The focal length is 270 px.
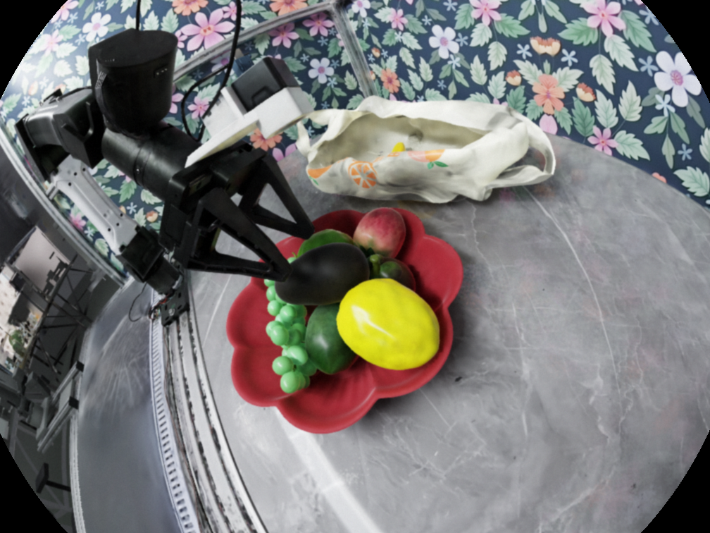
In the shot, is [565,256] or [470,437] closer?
[470,437]

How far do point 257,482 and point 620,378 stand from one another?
1.165 ft

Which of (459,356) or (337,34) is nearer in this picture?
(459,356)

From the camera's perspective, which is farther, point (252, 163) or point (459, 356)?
point (459, 356)

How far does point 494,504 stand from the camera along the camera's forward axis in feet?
0.421

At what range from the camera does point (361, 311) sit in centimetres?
18.3

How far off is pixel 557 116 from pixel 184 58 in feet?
2.954

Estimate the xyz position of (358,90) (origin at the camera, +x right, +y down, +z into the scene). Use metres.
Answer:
(0.014, -0.602, 0.790)

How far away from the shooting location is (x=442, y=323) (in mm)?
200

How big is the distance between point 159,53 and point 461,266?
280mm

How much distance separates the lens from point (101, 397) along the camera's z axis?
347 mm

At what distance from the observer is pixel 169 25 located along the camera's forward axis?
1.254 ft

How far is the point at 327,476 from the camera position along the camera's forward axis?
0.616 ft

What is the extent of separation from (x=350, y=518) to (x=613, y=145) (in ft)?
2.161

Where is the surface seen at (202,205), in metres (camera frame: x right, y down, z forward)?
(-0.090, -0.036, 0.138)

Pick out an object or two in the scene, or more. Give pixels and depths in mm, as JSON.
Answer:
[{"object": "cream bag", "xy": [349, 164], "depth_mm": 346}, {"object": "yellow fruit", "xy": [383, 333], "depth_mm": 173}]

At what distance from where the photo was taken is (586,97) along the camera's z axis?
28.7 centimetres

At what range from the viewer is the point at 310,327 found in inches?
9.19
